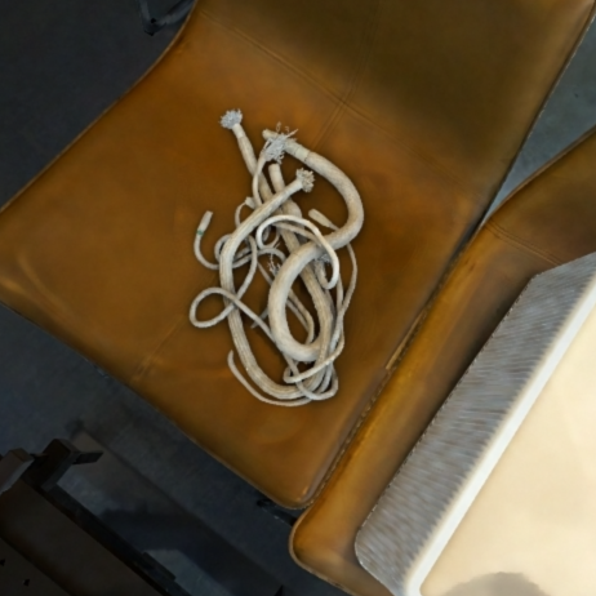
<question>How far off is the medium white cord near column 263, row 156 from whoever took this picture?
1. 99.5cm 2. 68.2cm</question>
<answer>2</answer>
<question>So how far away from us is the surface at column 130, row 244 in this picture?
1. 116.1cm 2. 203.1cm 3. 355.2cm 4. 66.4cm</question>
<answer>4</answer>
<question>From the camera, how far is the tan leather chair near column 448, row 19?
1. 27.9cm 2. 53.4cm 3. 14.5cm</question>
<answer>2</answer>
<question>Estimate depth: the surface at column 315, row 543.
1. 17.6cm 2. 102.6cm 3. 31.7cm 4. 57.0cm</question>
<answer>4</answer>
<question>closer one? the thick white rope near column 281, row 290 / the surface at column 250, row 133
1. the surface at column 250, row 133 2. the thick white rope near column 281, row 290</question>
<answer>2</answer>
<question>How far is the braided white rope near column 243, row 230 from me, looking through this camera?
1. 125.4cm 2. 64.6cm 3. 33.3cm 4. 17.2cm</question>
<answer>2</answer>
